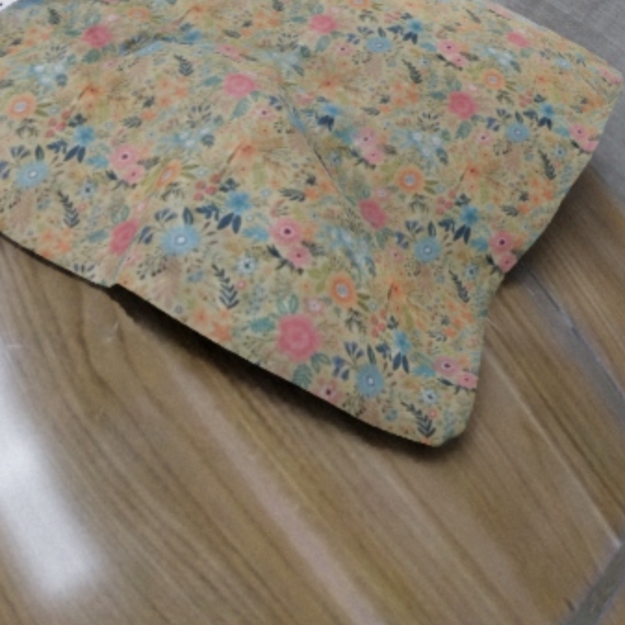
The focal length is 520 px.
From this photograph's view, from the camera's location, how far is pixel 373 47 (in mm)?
358

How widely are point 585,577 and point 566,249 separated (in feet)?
0.920

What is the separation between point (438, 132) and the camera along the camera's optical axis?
0.350 meters

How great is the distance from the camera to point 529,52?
0.386m

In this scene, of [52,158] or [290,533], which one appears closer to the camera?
[290,533]

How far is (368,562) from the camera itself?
23.1 centimetres

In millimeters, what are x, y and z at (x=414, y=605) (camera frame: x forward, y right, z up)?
(225, 50, -145)

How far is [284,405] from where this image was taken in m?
0.264

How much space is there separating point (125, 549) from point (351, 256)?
19.2 centimetres

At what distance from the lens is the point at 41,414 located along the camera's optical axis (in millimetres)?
225

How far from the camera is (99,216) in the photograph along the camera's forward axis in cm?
28.1

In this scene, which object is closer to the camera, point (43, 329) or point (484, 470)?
point (43, 329)

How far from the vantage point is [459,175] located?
0.347 metres

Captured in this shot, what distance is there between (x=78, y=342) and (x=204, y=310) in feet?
0.228

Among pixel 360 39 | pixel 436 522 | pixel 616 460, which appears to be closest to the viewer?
pixel 436 522

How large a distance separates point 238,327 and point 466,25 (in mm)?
331

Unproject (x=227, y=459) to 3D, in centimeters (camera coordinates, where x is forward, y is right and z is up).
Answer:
(24.0, -4.2, -6.9)
